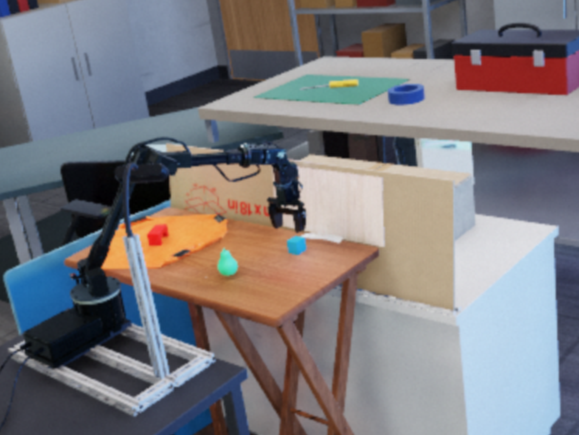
i need the depth for the point at (457, 353)
A) 1.30 meters
B) 1.84 meters
B
Quick one: depth of the point at (477, 61)?
A) 1.50 meters
B) 2.65 meters
C) 8.26 meters
D) 4.68 meters
B
I'd like the distance from the camera to the point at (505, 365).
A) 3.85 meters
B) 7.40 meters
C) 2.00 meters
C
Estimate depth: the point at (160, 194).
A) 2.93 meters
B) 5.70 meters
A
In terms of distance from the camera, by what margin does the point at (72, 196) exceed the point at (534, 227)?
A) 0.74 meters
B) 1.26 meters
A
